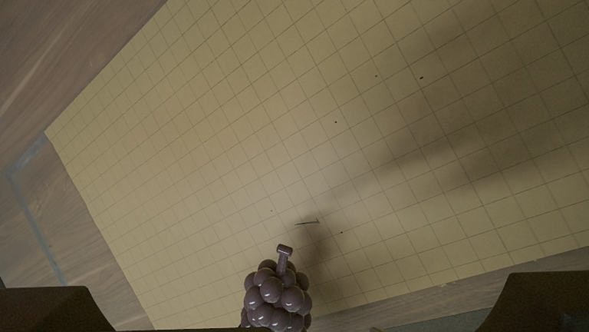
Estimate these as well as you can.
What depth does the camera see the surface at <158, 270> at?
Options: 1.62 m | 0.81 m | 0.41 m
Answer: 0.41 m
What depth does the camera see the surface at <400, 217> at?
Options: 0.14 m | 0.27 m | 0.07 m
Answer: 0.27 m
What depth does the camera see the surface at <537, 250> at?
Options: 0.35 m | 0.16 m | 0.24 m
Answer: 0.24 m
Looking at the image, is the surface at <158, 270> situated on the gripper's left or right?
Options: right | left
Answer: left
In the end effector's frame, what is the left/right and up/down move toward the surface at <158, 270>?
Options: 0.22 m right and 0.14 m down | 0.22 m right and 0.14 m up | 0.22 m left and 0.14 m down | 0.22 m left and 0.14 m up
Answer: 0.22 m left and 0.14 m down
